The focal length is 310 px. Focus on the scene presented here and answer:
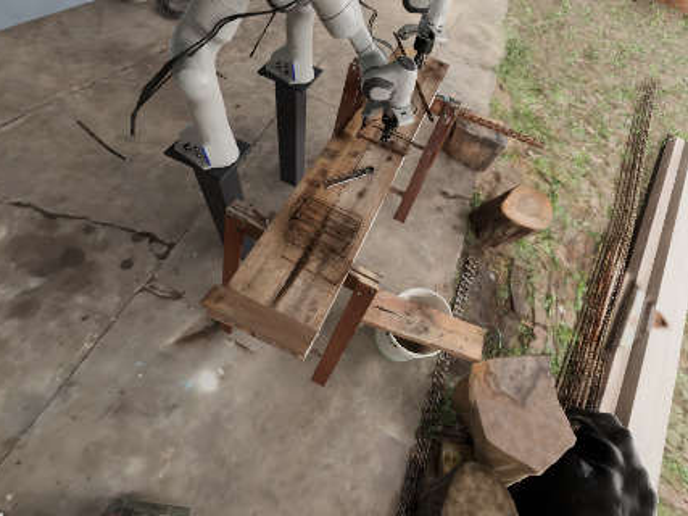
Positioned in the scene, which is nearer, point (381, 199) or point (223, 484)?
point (381, 199)

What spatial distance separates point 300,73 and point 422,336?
4.162 feet

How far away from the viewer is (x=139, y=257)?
68.29 inches

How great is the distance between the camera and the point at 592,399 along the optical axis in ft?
5.529

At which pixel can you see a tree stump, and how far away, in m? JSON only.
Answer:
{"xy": [513, 221], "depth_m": 1.809}

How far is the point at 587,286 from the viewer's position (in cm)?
208.1

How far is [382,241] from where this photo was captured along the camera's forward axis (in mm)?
1982

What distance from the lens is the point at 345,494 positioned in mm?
1378

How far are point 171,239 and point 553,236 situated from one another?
8.335ft

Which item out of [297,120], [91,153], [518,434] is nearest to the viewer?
[518,434]

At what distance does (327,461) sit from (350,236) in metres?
1.063

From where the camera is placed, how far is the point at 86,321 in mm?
1553

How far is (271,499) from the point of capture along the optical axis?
1336 millimetres

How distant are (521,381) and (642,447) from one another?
34.98 inches

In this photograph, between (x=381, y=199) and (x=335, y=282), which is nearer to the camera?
(x=335, y=282)

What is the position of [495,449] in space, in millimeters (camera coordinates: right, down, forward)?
(569, 715, 1160)

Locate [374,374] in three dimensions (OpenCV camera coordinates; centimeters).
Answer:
(16.0, 60.4, 161.9)

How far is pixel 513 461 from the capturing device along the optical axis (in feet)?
3.807

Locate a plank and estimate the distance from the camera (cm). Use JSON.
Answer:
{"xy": [466, 341], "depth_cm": 131.8}
